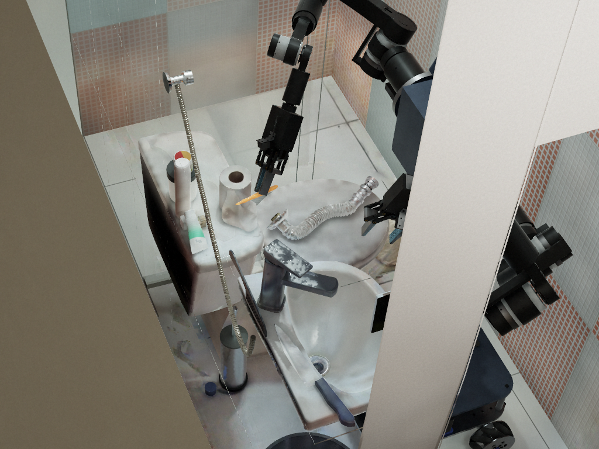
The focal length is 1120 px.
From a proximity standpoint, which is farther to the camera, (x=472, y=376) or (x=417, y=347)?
(x=472, y=376)

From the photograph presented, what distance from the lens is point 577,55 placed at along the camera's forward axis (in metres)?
1.512

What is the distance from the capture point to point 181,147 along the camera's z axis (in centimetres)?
342.0

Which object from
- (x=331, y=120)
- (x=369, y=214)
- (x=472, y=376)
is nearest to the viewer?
(x=369, y=214)

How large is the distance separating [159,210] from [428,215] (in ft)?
6.124

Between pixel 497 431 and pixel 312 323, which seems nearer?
pixel 312 323

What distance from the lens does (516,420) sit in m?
3.777

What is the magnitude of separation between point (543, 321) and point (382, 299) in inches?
66.16

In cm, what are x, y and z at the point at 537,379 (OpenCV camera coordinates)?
(80.4, 52.5, 379.2)

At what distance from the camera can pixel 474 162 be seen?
1593 millimetres

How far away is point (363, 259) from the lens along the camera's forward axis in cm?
360.0

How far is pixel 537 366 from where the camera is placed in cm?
376.6

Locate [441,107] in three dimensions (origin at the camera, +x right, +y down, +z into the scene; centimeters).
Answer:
(18.7, -15.3, 147.1)

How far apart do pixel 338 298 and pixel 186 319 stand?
1302mm

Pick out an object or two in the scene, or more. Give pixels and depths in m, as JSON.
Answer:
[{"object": "kitchen knife", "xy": [341, 412], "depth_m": 2.464}, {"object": "flexible ribbed hose", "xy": [202, 194], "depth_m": 2.946}, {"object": "toilet cistern", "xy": [197, 290], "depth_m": 3.274}, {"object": "flexible drain hose", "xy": [351, 206], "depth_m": 3.651}]

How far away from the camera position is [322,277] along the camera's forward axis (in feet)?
8.457

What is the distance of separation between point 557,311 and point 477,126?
2126 millimetres

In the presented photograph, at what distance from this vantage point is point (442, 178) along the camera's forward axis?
5.214ft
